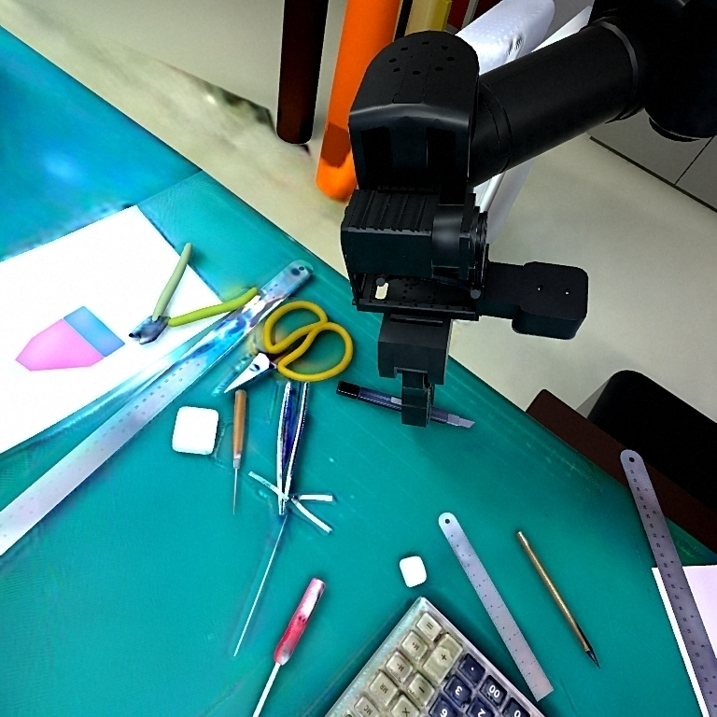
Query: Compute the depth of the white rounded square block at (x=188, y=435) in camera coordinates.
(a) 849 millimetres
(b) 523 millimetres
Result: (b) 523 millimetres
Query: From where the camera sits, does the tweezers at (x=291, y=434) lie nearer than the spot at pixel (x=314, y=607)?
(a) No
(b) Yes
Result: (a) No
Query: Which is nearer to us in this shot, the black utility knife at (x=397, y=402) or the small red screwdriver at (x=306, y=611)?
(a) the black utility knife
(b) the small red screwdriver
Result: (b) the small red screwdriver
Query: Are the camera and the short steel ruler at (x=485, y=585) separated by more than 200 millimetres?
(a) No
(b) Yes
Result: (b) Yes
Query: If I'm looking through this camera, how far away is the long steel ruler at (x=209, y=348)?
(a) 593 millimetres
(b) 2071 millimetres
(c) 1108 millimetres
Result: (a) 593 millimetres
Query: Which one is closer up, the spot at pixel (x=449, y=673) or the spot at pixel (x=110, y=307)?
(a) the spot at pixel (x=110, y=307)
(b) the spot at pixel (x=449, y=673)
Result: (b) the spot at pixel (x=449, y=673)
Query: What's the spatial distance between the black utility knife at (x=397, y=402) and the tweezers at (x=291, y=434)?
(a) 40 millimetres
(b) 69 millimetres
(c) 120 millimetres
Result: (c) 120 millimetres
